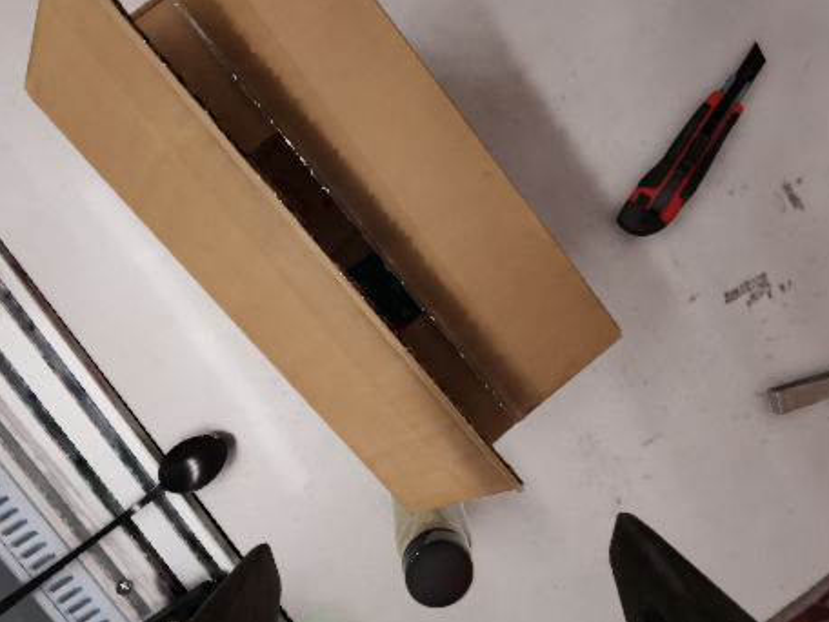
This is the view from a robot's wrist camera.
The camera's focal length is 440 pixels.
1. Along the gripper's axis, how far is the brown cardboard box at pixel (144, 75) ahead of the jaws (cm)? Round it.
10 cm
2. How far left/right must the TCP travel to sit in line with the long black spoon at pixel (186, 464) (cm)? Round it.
18 cm to the left
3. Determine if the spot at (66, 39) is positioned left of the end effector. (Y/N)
Y
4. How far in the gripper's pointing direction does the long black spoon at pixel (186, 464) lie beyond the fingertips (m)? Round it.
0.20 m
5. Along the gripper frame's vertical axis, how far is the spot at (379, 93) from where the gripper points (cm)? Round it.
9 cm up
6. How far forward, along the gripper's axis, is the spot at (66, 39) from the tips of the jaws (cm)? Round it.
11 cm
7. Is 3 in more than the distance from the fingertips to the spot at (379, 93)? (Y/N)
N
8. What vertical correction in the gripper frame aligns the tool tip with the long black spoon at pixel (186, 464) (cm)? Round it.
17 cm down
